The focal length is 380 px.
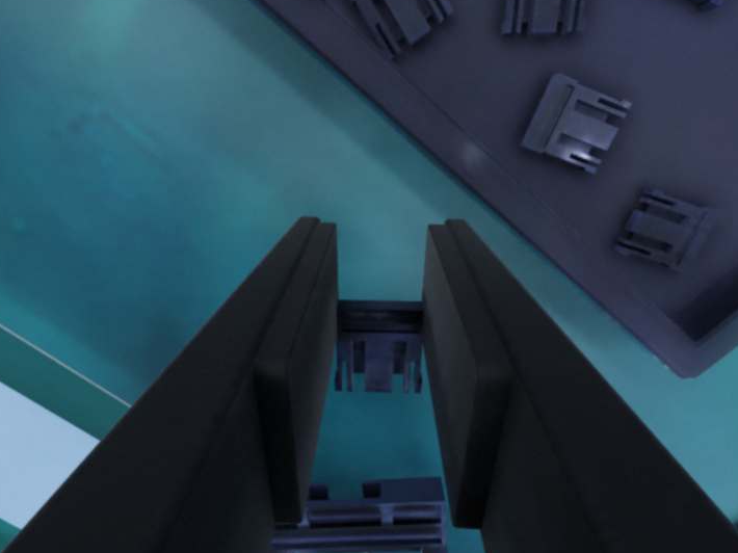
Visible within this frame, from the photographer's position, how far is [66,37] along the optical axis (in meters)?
0.11

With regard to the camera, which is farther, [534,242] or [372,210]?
[372,210]

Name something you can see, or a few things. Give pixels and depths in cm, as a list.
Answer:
- plastic latch (370, 351): 7.7 cm

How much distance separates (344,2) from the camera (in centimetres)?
9.2

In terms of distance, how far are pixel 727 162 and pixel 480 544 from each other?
172 mm

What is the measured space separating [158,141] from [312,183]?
49 millimetres

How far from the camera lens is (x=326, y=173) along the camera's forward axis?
11.9 cm

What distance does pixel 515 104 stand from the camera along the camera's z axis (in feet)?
0.33

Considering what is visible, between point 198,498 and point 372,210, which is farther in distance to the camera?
point 372,210

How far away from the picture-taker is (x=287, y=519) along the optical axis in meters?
0.04

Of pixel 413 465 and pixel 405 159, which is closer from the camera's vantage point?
pixel 405 159

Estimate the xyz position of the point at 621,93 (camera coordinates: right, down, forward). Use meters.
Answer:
(0.066, -0.048, 0.098)

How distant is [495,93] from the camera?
0.10m

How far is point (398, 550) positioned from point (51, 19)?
181 mm

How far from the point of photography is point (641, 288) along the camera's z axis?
116 millimetres

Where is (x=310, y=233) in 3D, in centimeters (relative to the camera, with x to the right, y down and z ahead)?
(-1.0, -0.7, 6.2)

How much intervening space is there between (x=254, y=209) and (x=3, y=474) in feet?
5.61

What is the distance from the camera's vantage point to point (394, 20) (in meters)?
0.09
